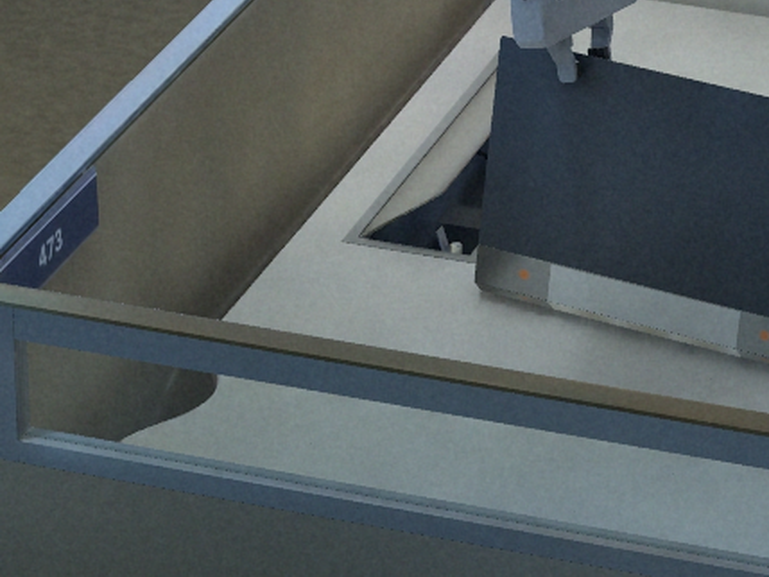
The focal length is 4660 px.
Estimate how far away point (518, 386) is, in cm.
376.9
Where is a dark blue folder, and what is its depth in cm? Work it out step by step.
Pixel: (692, 232)
Edges: (643, 331), (701, 81)
Size in pixels = √((701 − 643)² + (331 − 81)²) = 257 px
Real size ≈ 25.4 cm
Depth = focal length × real size ÷ size in pixels = 4660 × 25.4 ÷ 257 = 460.6 cm
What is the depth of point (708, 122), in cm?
435.9
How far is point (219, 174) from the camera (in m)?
4.476
